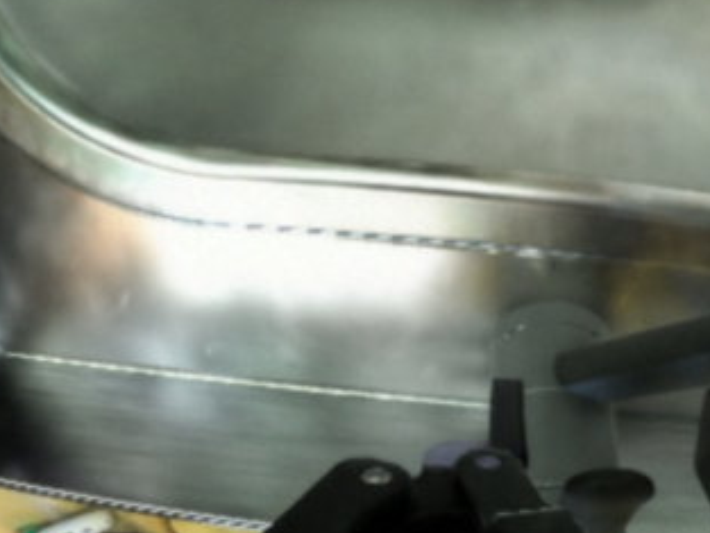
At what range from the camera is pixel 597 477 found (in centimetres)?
13.2

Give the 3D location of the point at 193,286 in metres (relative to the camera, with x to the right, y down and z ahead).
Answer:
(-0.062, 0.007, 0.285)

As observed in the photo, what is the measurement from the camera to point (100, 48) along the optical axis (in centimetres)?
25.1

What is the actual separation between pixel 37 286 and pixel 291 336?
0.365 ft

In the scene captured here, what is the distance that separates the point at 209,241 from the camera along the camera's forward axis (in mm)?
266

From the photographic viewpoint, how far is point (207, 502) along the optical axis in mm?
281

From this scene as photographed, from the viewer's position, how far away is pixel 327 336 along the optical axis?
293 millimetres

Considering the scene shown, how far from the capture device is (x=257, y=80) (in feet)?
0.88

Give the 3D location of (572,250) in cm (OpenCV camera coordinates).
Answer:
(7.1, -0.6, 23.9)

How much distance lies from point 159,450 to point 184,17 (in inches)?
6.80

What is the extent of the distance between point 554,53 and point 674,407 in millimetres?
155

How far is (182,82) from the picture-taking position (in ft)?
0.86

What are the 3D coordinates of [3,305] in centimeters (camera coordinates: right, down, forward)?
(-15.8, 1.4, 31.2)

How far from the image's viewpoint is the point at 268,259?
26.8cm

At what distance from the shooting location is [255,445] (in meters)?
0.30
